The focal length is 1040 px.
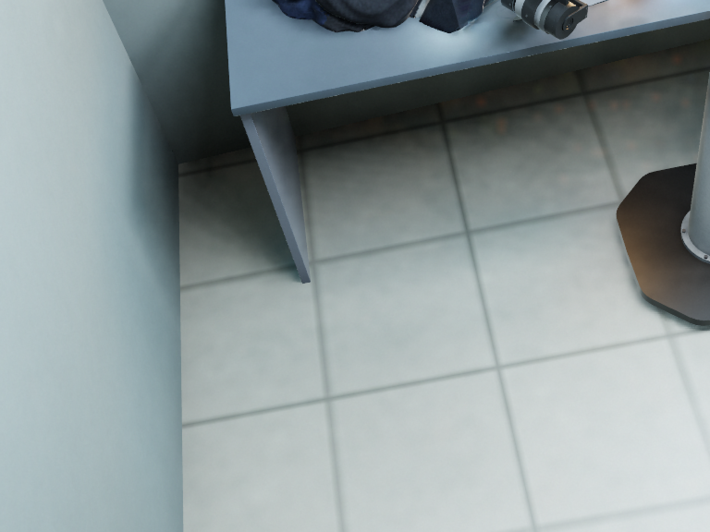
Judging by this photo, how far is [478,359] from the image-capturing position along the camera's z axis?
274.1 centimetres

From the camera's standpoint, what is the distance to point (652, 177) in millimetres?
2934

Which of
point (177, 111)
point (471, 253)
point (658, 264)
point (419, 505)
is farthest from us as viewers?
point (177, 111)

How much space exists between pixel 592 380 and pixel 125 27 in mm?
1580

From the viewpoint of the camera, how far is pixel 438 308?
9.365 feet

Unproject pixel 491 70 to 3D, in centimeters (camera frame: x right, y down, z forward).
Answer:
(42.2, -60.6, 323.1)

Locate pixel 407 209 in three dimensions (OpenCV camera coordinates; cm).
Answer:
(15.4, -16.8, 307.7)

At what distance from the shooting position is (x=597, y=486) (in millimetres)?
2486

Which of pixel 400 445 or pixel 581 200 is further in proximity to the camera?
pixel 581 200

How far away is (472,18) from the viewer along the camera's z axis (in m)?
2.394

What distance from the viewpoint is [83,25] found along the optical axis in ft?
8.476

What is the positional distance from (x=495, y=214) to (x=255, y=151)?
0.816 metres

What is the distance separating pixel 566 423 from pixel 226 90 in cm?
139.9

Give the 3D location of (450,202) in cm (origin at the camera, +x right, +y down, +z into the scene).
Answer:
(28.1, -18.6, 306.3)

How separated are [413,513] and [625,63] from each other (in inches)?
63.19

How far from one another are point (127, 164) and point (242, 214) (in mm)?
520

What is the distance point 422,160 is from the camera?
317.8 cm

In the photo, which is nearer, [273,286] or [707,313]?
[707,313]

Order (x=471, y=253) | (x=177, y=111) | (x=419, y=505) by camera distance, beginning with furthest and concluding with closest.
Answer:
1. (x=177, y=111)
2. (x=471, y=253)
3. (x=419, y=505)

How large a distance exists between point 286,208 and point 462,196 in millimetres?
597

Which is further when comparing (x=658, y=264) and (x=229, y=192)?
(x=229, y=192)

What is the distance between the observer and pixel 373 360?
2.794m

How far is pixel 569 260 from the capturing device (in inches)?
113.13
